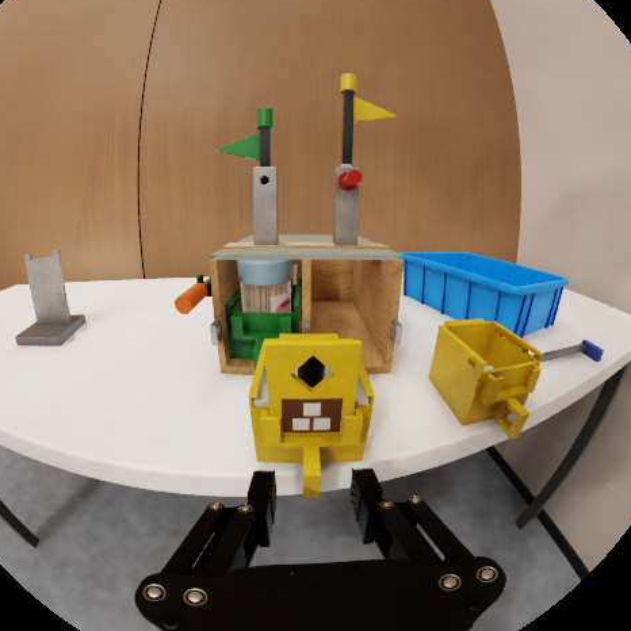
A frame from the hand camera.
If the hand keeps moving straight where it points, how far until the fingertips are level with the spot at (111, 428) (inches)?
=> ~1.8 inches
If the hand keeps moving straight where it points, how far until the fingertips are level with the stand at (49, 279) (inches)?
=> ~6.4 inches
If the hand keeps moving straight where it points, how far until the fingertips are level with the yellow card (inches)?
=> ~0.7 inches
